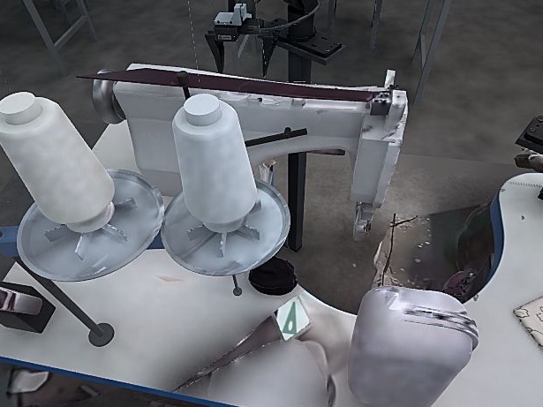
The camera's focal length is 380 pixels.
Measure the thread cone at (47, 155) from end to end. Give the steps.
True size ~ 12.7 cm
Endpoints: (6, 97), (99, 227)
Apparent size = sqrt((99 - 6)**2 + (227 - 97)**2) = 160 px
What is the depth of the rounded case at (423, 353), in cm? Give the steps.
True size ~ 11.6 cm
Endpoints: (352, 335), (466, 364)
Apparent size = sqrt((466 - 352)**2 + (364 - 335)**2) = 118 px
Distance from the camera = focal length * true size / apparent size = 380 * 11.6 / 118 = 37.4 cm
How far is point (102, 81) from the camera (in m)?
0.598
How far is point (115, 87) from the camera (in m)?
0.587
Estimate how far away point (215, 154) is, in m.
0.285
